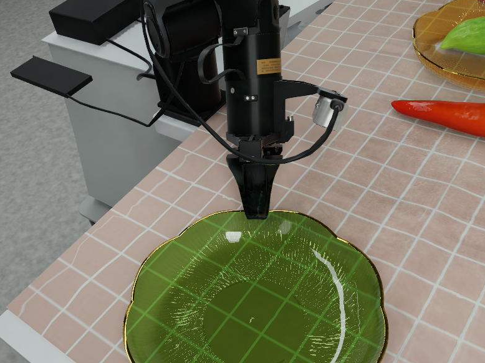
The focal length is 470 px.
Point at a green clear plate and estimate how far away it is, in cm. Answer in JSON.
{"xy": [255, 322], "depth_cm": 47.7}
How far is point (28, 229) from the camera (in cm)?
171.2
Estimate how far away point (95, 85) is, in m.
1.19
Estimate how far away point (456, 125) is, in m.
0.60
